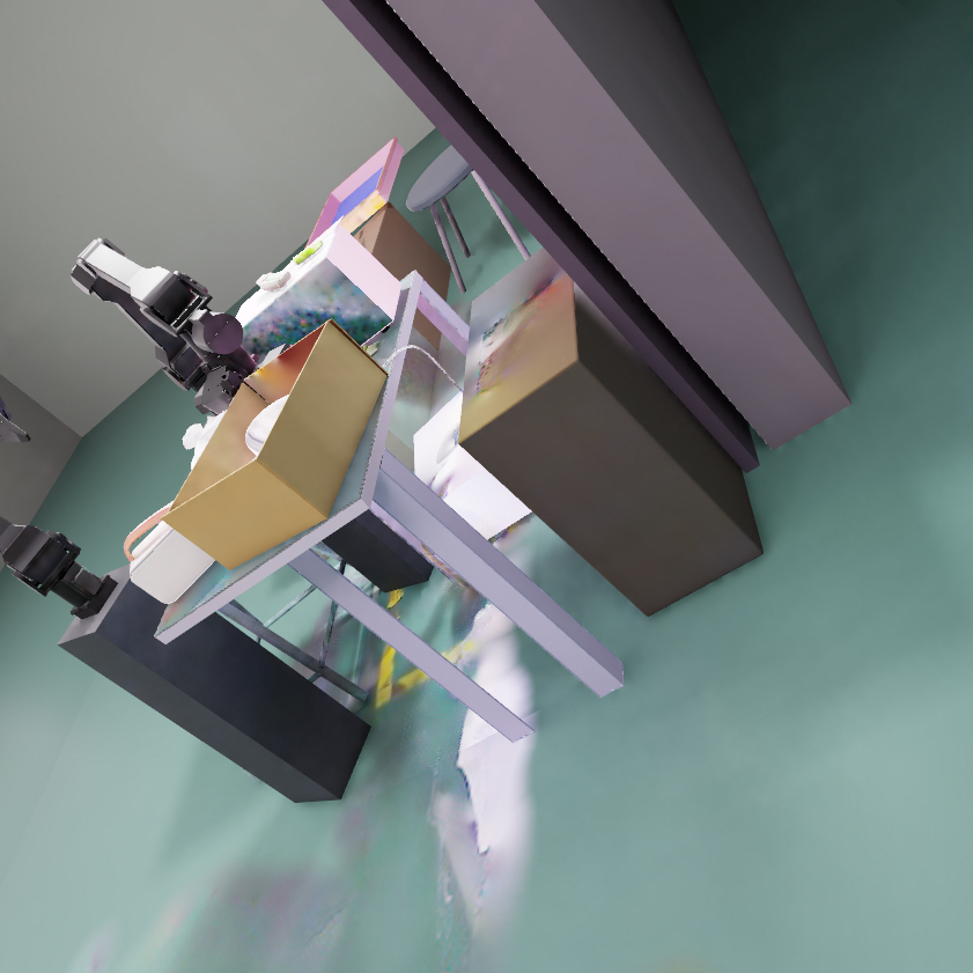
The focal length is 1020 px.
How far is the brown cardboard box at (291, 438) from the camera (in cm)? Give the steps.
Real size ≈ 34.2 cm
Edges: (217, 561), (352, 337)
Size in the image = √((352 − 217)² + (561 − 337)²) = 262 px
Distance from the camera = focal length × real size / size in the image = 1020 × 34.2 / 262 = 133.1 cm
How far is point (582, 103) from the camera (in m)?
1.283
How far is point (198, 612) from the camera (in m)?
1.316
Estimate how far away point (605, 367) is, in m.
1.333
